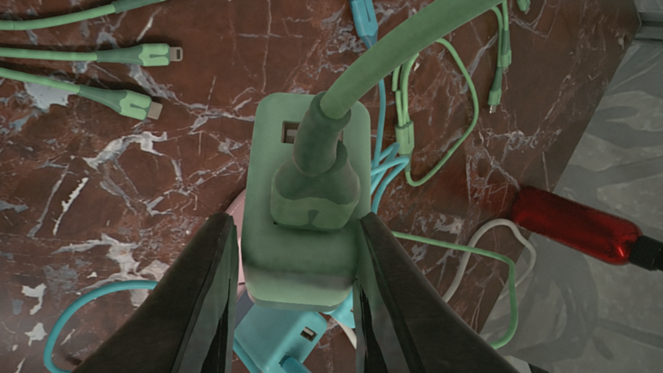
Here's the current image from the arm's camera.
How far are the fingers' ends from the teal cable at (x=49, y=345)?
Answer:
~15.9 cm
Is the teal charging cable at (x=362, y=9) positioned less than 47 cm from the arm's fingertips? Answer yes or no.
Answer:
Yes
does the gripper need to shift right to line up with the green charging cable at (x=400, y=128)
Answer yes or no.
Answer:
Yes
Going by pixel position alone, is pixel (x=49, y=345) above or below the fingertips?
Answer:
Below
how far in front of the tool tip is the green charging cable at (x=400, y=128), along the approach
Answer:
~22.2 cm
